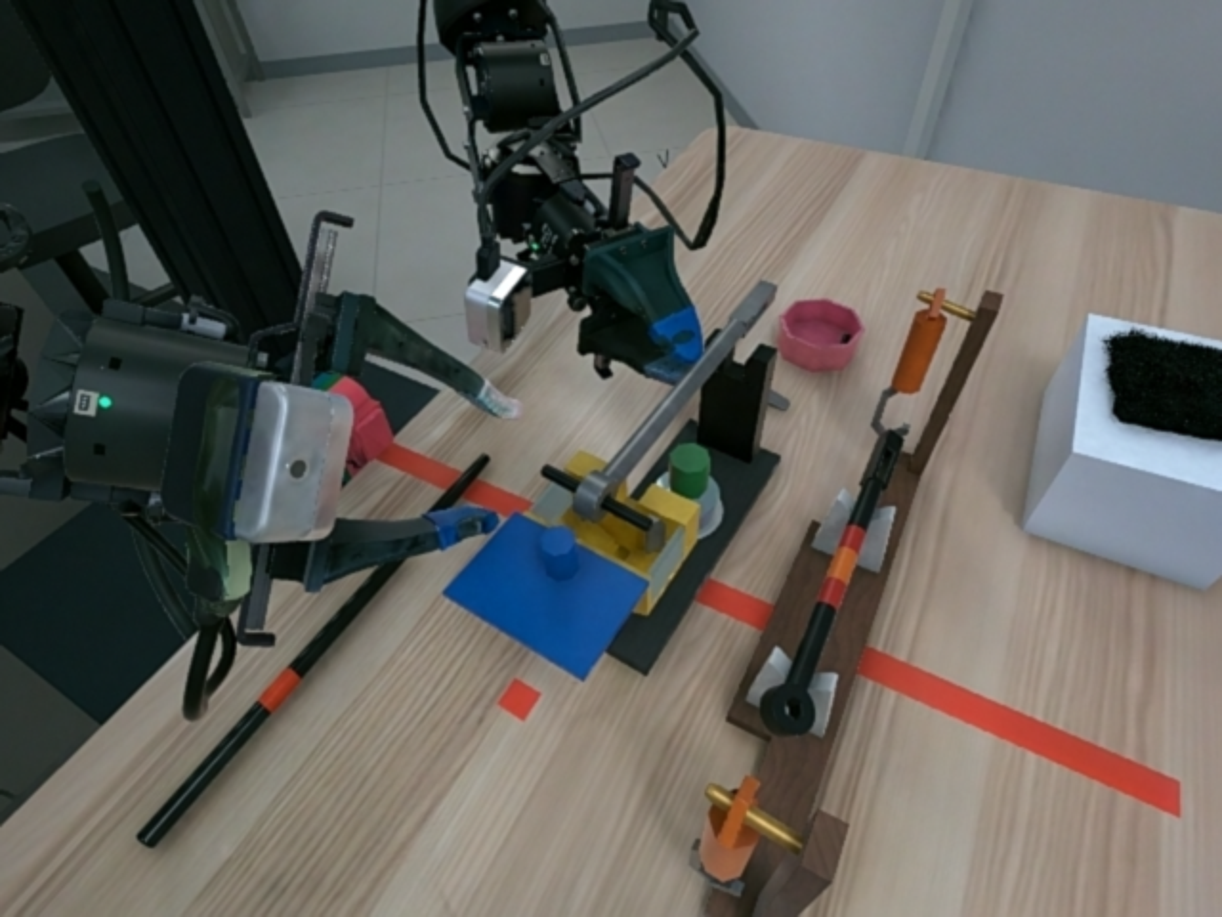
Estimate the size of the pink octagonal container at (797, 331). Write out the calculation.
True span ≈ 7.2 cm
Opposite edges: (779, 319), (859, 351)
Span in the image = √((859 - 779)² + (351 - 319)²) = 86 px
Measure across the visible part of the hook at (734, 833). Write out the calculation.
True span ≈ 2.0 cm
Opposite edges: (704, 824), (757, 840)
Span in the image = √((757 - 704)² + (840 - 824)²) = 55 px
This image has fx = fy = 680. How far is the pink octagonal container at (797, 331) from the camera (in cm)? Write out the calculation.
Depth = focal length · true span / span in the image = 680 · 7.2 / 86 = 56.9 cm
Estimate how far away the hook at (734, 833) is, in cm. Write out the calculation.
Depth = focal length · true span / span in the image = 680 · 2.0 / 55 = 24.7 cm
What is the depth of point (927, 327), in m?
0.41
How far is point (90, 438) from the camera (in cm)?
21.3
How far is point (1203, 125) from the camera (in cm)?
90.2
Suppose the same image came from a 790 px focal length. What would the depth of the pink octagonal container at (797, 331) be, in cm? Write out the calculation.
Depth = focal length · true span / span in the image = 790 · 7.2 / 86 = 66.1 cm
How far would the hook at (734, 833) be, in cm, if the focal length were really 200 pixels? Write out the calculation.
Depth = focal length · true span / span in the image = 200 · 2.0 / 55 = 7.3 cm
